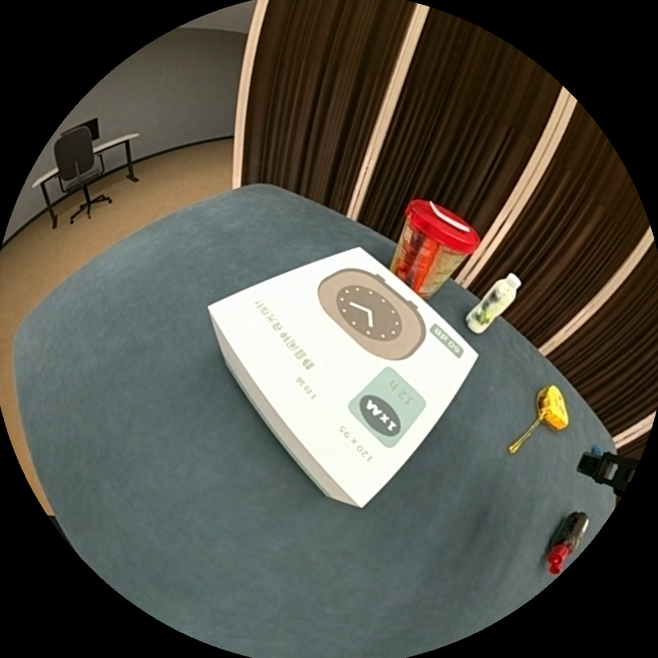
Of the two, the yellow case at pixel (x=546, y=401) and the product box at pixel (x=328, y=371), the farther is the yellow case.
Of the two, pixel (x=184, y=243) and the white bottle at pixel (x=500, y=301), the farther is pixel (x=184, y=243).
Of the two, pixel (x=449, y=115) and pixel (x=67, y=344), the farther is pixel (x=449, y=115).
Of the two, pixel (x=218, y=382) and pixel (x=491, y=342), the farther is pixel (x=491, y=342).
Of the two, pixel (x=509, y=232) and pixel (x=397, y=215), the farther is pixel (x=397, y=215).
